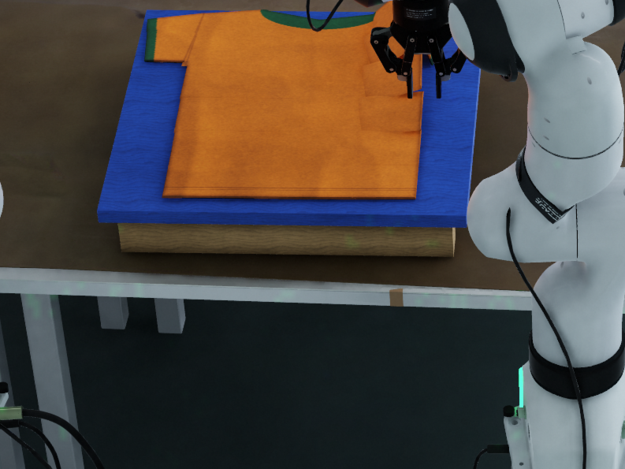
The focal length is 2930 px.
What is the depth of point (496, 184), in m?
3.45
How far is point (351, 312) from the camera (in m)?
4.87
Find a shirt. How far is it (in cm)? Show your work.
Location: (258, 102)
Endpoints: (177, 114), (423, 98)
Span in the image = √((423 − 177)² + (114 − 98)²) = 247 px
True span ≈ 32.9 cm
Depth = focal length × true span ÷ span in the image = 2930 × 32.9 ÷ 247 = 390.3 cm
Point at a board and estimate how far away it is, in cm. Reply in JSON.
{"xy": [437, 225], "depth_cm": 374.8}
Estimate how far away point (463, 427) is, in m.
4.65
